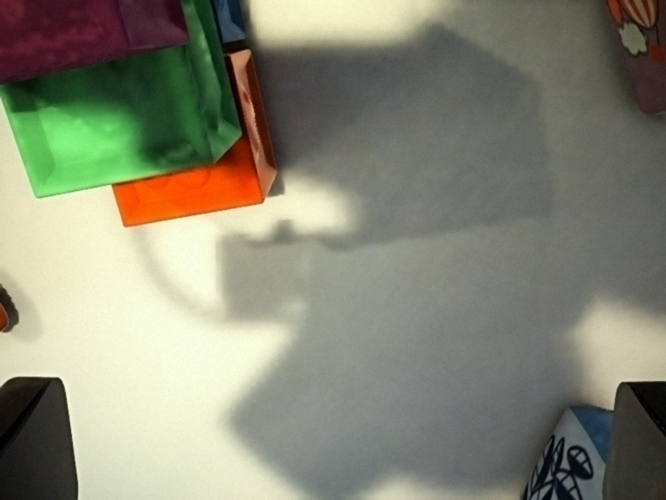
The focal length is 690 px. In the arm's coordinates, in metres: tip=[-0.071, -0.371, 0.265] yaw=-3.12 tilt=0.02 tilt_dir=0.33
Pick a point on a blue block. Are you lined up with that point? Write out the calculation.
Blue block: at (231, 15)
Spot straight below the gripper: (343, 150)
Gap right in the image ≈ -0.045 m
Gap up in the image ≈ 0.056 m
Image right, in the arm's axes = (cos(yaw), sin(yaw)) = (cos(-3.12), sin(-3.12)) = (-1.000, -0.022)
Image up, in the arm's axes = (-sin(yaw), cos(yaw)) = (0.022, -1.000)
Move = gap right × image right + gap up × image up = -0.045 × (-1.000, -0.022) + 0.056 × (0.022, -1.000) = (0.046, -0.055) m
New position = tip + move = (-0.071, -0.371) + (0.046, -0.055) = (-0.025, -0.426) m
Distance to move = √(0.046² + (-0.055)²) = 0.072 m
Lined up (within 0.02 m)? 0.072 ≥ 0.02, so no
